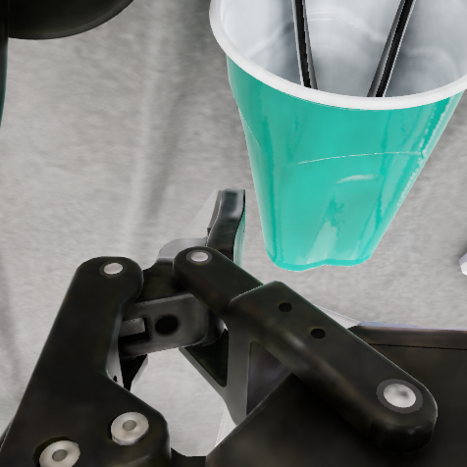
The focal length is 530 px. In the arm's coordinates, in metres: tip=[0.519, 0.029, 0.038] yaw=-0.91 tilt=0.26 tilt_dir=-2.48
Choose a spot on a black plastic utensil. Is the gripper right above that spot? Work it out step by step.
Black plastic utensil: at (389, 50)
Going straight down, the gripper lands at: (369, 174)
Error right in the picture ≈ 0.010 m
Error up in the picture ≈ 0.021 m
Picture right, in the arm's axes = (cos(yaw), sin(yaw)) = (cos(-0.91), sin(-0.91)) = (0.614, -0.790)
Picture up, in the arm's axes = (-sin(yaw), cos(yaw)) = (0.790, 0.614)
Move = error right · picture right + error up · picture up = 0.010 · (0.614, -0.790) + 0.021 · (0.790, 0.614) = (0.023, 0.005) m
New position = tip + move = (0.519, 0.029) + (0.023, 0.005) = (0.542, 0.034) m
Length of the move = √(0.023² + 0.005²) = 0.024 m
Lined up (within 0.02 m)? 0.024 ≥ 0.02, so no
